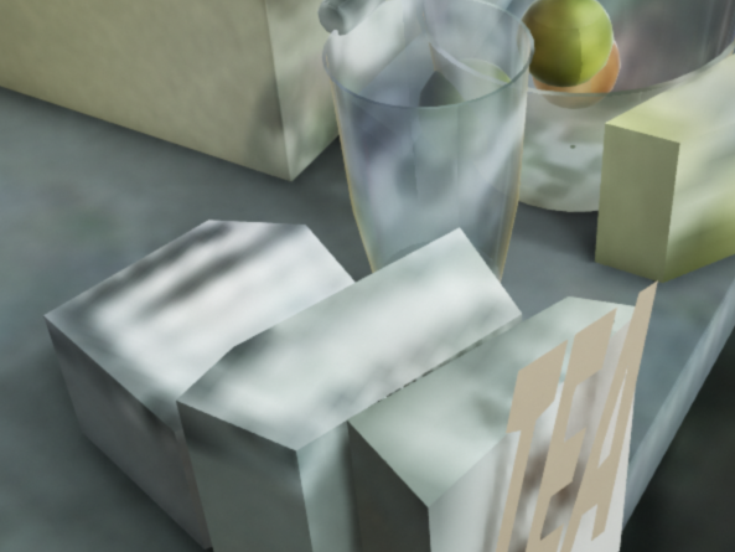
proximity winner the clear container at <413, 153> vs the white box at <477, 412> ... the white box
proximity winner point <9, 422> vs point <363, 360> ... point <363, 360>
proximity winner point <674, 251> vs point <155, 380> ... point <155, 380>
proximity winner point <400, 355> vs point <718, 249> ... point <400, 355>
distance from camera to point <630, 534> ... 61.6 centimetres
